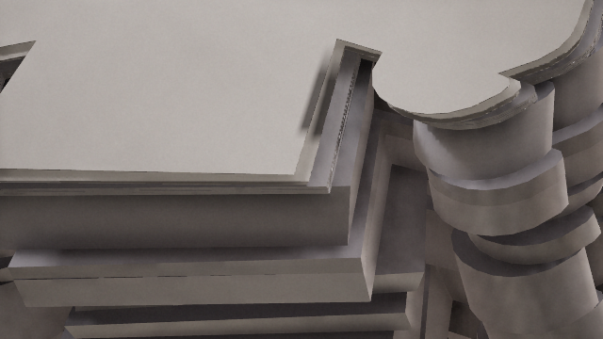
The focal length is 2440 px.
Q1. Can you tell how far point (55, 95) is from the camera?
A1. The camera is separated from point (55, 95) by 792 millimeters.

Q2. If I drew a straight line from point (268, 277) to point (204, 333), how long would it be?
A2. Going straight from point (268, 277) to point (204, 333) covers 56 millimeters.

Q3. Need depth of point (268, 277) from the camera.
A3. From the lens, point (268, 277) is about 759 millimeters away.

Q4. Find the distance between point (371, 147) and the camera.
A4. The distance between the camera and point (371, 147) comes out to 784 millimeters.

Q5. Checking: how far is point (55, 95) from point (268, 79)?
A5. The estimated distance from point (268, 79) to point (55, 95) is 72 millimeters.

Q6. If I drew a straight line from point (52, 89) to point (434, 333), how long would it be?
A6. The straight-line distance between point (52, 89) and point (434, 333) is 159 millimeters.

